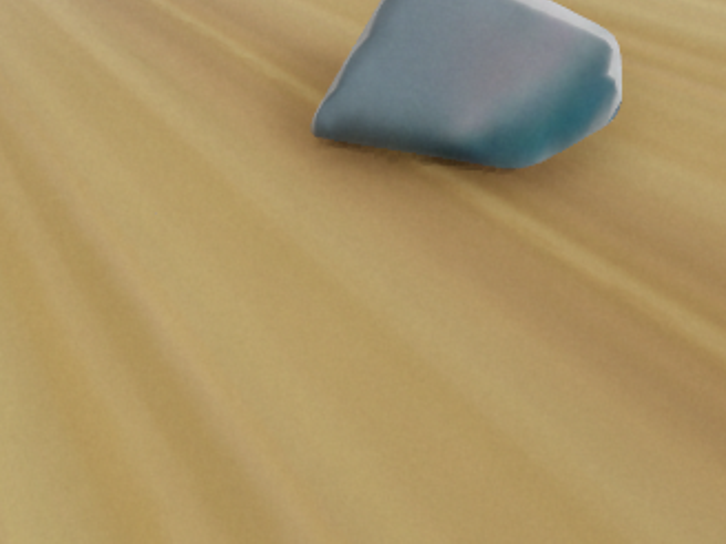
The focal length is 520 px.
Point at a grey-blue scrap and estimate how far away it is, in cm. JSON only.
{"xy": [503, 80], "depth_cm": 7.6}
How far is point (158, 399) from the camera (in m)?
0.063
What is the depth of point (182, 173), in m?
0.094
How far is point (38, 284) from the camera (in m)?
0.079
